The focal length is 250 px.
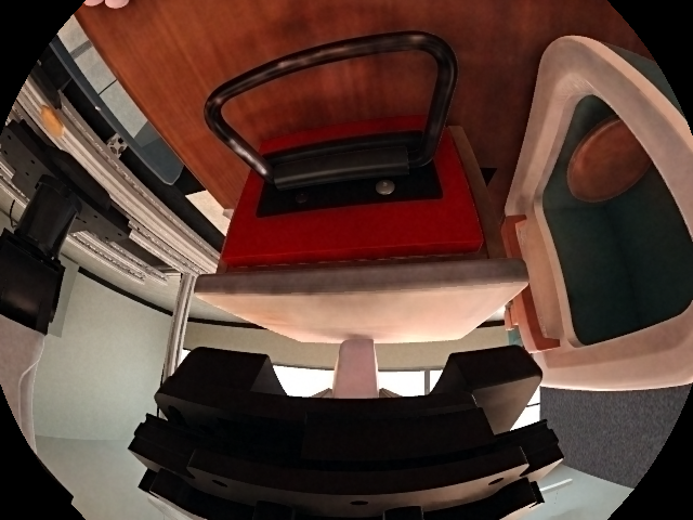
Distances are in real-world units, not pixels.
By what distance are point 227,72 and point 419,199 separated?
0.12 meters

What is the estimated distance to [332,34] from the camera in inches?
3.31

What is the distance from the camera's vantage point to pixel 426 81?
4.11 inches

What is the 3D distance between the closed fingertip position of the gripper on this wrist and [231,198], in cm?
18.2

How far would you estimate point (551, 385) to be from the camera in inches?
3.97

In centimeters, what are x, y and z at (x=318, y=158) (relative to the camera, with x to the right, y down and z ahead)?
(-1.2, -4.5, 10.7)

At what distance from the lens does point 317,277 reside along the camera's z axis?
0.09 m

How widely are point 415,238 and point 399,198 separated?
1.9 cm

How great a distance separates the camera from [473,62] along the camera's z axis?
0.290 feet

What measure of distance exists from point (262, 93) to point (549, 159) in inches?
6.41

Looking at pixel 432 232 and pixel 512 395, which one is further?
pixel 432 232

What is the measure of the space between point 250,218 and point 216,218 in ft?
4.89

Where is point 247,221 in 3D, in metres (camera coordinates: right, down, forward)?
(-0.048, -0.018, 0.115)

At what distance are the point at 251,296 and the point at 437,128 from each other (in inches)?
3.96

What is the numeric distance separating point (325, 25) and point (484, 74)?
3.26 inches

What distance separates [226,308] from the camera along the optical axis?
0.12 m

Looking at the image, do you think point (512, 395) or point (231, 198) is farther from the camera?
point (231, 198)

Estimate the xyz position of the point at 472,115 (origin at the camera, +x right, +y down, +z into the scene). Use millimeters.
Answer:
(73, -84, 118)

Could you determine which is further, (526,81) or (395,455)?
(526,81)

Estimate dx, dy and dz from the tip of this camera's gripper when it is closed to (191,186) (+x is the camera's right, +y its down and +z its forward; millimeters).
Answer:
(-333, -238, 306)

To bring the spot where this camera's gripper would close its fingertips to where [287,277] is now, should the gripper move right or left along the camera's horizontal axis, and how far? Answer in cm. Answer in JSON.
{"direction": "left", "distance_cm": 2.8}

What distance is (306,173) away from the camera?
10.7 centimetres

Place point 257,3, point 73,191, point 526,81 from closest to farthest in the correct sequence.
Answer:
point 257,3 < point 526,81 < point 73,191

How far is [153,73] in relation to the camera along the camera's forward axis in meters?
0.09

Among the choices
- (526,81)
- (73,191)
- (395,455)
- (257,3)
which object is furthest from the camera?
(73,191)

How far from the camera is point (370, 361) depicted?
163mm

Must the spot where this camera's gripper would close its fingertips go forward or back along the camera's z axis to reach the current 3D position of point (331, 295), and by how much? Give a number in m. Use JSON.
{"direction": "back", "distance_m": 0.052}
